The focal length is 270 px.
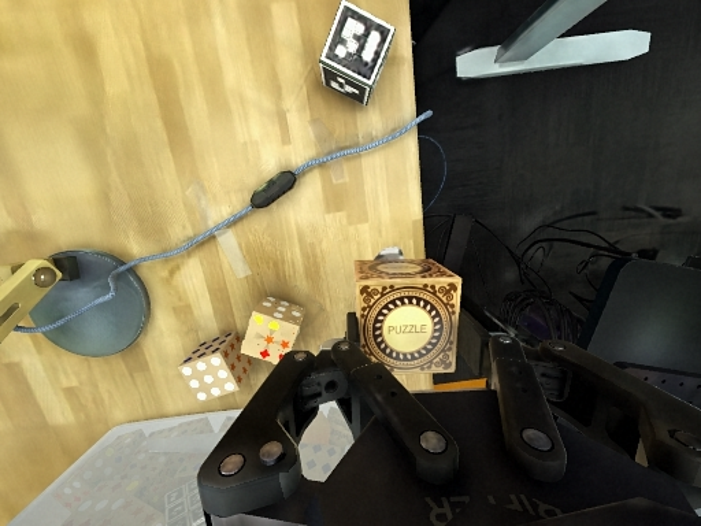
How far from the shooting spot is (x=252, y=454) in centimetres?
6.9

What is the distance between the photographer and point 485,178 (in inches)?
41.16

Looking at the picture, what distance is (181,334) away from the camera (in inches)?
14.76

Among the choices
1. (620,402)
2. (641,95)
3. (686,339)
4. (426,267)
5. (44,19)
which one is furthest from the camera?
(641,95)

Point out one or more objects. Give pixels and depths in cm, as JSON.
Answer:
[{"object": "wooden cube", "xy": [282, 318], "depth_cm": 31.9}, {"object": "puzzle box", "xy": [411, 317], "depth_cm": 15.2}, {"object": "desk lamp", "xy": [66, 291], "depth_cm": 34.3}, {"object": "lamp cord switch", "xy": [278, 181], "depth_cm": 31.5}]

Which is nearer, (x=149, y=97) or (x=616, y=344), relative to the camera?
(x=149, y=97)

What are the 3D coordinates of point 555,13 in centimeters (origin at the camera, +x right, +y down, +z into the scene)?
(49.9, -60.9, 66.5)

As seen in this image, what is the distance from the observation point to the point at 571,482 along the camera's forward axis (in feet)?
0.200

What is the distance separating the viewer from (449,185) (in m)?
1.048

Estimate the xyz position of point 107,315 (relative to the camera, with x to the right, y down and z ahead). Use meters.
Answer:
(-0.313, 0.068, 0.352)

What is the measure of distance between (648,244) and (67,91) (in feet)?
5.737

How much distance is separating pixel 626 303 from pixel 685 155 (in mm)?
1253

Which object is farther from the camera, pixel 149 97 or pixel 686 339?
pixel 686 339

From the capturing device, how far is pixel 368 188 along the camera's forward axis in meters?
0.336

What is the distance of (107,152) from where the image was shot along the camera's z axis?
0.319 m

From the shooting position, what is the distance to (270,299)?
1.167 feet

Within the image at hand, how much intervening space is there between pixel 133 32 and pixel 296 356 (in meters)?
0.398

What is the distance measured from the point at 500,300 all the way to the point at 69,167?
131.4 centimetres
